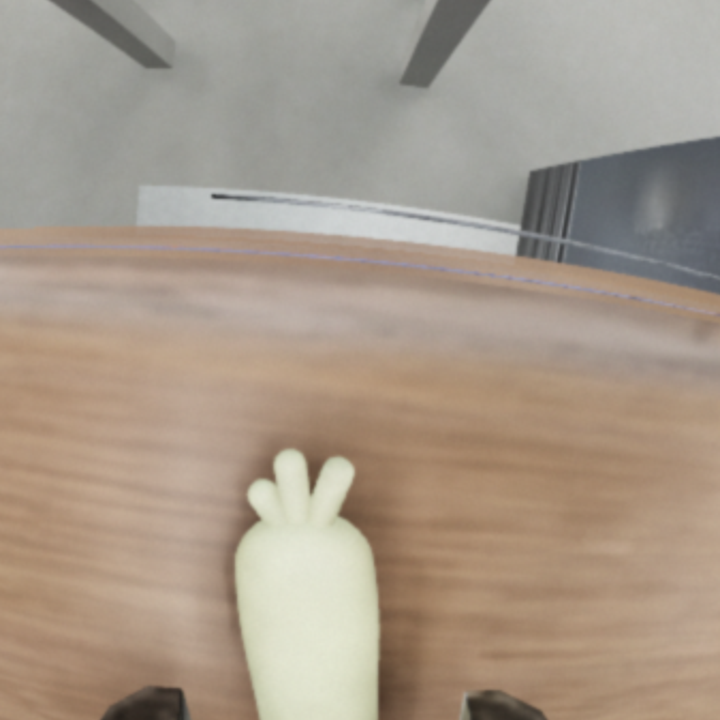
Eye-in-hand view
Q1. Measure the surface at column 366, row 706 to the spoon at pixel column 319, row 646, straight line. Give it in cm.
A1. Just about 1.9 centimeters.

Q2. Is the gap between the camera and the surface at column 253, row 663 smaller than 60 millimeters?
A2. no

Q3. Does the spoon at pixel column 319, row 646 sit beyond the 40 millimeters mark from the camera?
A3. yes

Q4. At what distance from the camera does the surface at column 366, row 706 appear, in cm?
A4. 8.7 centimeters or so.

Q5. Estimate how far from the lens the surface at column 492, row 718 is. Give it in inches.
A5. Roughly 2.7 inches.

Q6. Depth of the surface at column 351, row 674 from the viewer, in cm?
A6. 8.3 centimeters from the camera.

